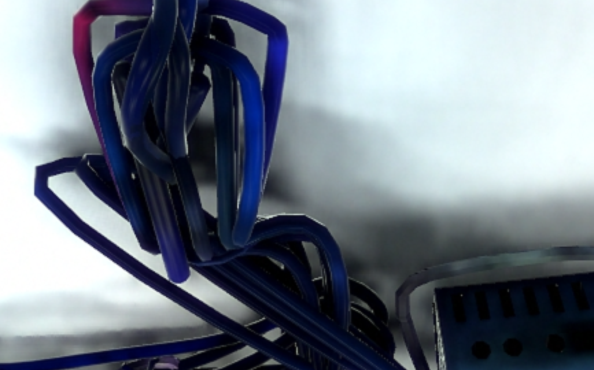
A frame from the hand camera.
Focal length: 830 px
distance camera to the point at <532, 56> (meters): 0.145
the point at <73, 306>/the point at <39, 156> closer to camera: point at <39, 156>
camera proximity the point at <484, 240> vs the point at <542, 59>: point at <542, 59>
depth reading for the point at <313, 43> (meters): 0.143
